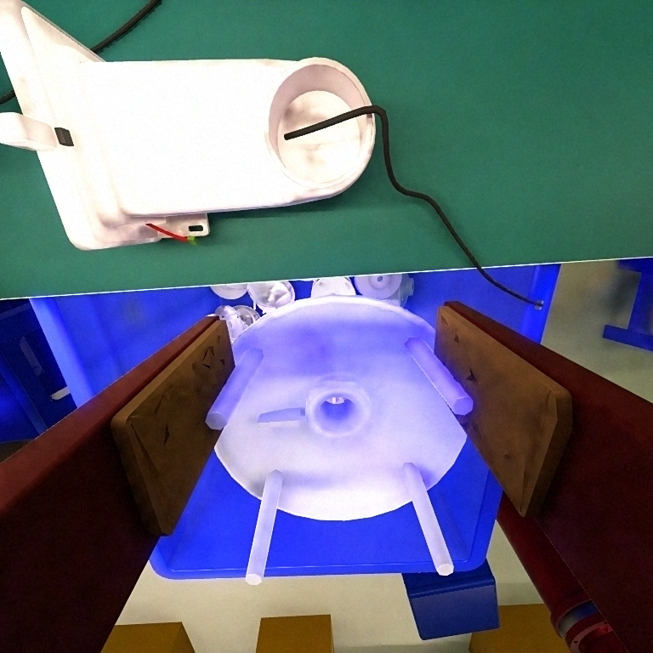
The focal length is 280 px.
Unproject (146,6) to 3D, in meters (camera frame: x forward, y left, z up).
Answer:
(0.146, 0.094, 0.167)

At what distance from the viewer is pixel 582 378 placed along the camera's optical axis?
36 mm

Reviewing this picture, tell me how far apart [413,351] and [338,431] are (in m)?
0.040

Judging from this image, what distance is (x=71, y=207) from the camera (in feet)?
0.401

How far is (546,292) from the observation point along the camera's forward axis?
265mm

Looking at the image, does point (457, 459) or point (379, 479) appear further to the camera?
point (457, 459)

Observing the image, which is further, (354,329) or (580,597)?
(580,597)

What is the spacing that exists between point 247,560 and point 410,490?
0.481m

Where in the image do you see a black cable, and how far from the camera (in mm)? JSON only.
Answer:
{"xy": [109, 39], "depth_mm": 151}

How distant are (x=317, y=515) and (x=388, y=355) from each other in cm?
6.6

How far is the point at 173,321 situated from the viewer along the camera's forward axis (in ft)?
1.477

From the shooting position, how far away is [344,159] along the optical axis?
14.7 centimetres

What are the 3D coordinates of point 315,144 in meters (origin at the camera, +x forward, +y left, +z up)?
(0.149, 0.006, 0.096)

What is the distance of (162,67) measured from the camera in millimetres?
117

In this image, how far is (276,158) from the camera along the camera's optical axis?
4.89 inches

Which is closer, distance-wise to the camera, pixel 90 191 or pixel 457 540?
pixel 90 191

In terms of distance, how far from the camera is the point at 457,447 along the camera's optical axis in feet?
0.304

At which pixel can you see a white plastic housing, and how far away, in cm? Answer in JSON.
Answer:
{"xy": [144, 134], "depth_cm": 12.5}

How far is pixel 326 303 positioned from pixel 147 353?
0.403m

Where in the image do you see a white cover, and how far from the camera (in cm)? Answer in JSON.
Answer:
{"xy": [305, 356], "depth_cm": 9.1}
